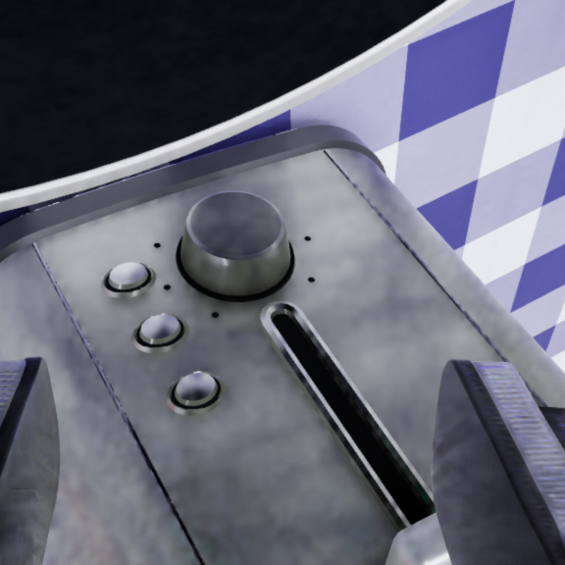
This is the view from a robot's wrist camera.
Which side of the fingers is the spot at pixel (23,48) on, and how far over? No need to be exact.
Left 3 centimeters.
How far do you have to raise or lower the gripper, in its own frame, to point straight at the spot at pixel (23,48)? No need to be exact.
Up 4 centimeters.
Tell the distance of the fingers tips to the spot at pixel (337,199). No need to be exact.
14 centimeters.
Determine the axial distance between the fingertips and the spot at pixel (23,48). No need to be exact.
2 centimeters.
